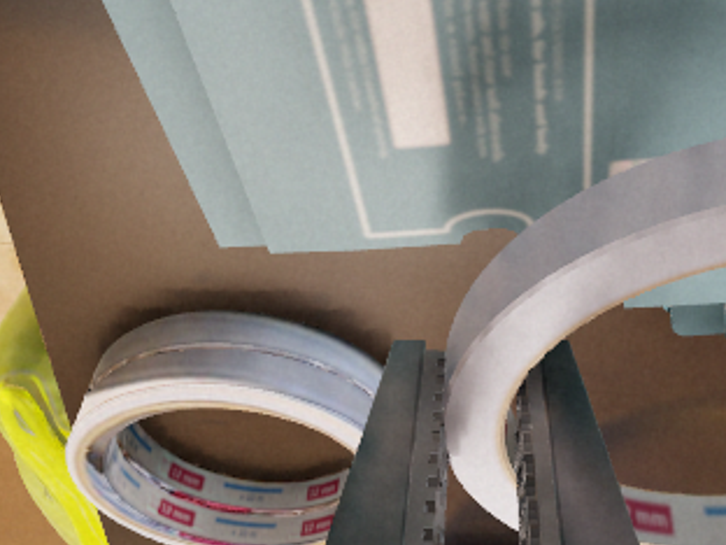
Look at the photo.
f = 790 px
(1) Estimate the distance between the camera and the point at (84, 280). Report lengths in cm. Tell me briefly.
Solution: Somewhere near 20.9 centimetres.
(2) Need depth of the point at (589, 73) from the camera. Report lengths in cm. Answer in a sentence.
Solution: The point at (589, 73) sits about 11.7 centimetres away.
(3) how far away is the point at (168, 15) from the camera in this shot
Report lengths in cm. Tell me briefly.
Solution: 12.4 centimetres.
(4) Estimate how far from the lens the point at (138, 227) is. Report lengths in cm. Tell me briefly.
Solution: 19.4 centimetres.
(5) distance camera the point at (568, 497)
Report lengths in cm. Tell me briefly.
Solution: Approximately 8.6 centimetres.
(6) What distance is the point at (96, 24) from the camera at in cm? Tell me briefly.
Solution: Roughly 15.7 centimetres from the viewpoint.
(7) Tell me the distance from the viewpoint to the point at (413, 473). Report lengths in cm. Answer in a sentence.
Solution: Its depth is about 9.3 centimetres.
